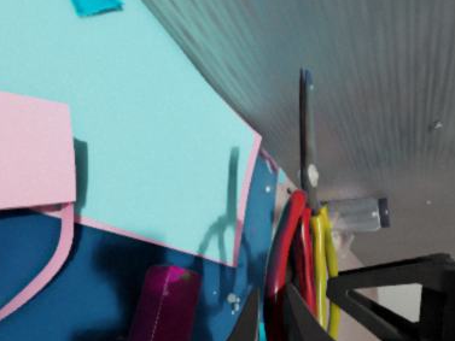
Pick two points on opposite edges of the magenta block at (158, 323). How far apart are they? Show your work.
Physical size ≈ 5.0 cm
Edges: (134, 316), (190, 333)
Size in the image = sqrt((190 - 134)^2 + (333 - 316)^2) = 59 px
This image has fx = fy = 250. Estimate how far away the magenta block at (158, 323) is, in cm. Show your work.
Distance from the camera = focal length * physical size / size in the image = 250 * 5.0 / 59 = 21.2 cm
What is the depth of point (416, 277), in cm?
14.5
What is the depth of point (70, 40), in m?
0.185
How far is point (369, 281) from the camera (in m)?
0.165
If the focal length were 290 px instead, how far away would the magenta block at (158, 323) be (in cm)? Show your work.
Distance from the camera = focal length * physical size / size in the image = 290 * 5.0 / 59 = 24.6 cm
